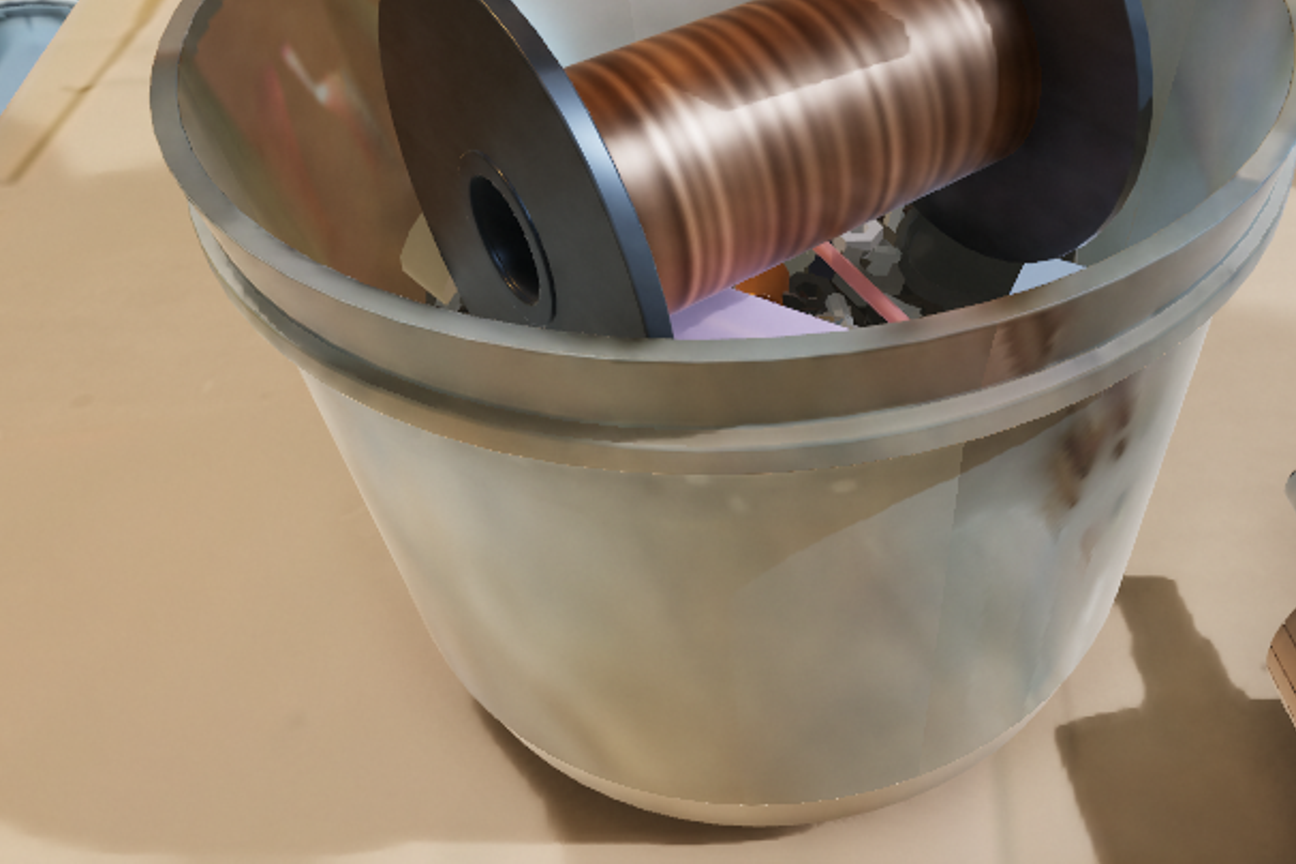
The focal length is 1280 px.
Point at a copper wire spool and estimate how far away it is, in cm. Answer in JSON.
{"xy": [666, 165], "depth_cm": 12.2}
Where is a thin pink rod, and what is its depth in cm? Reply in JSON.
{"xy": [884, 302], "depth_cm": 16.1}
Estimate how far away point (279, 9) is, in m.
0.142
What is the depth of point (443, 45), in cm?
11.9
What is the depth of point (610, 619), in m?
0.119
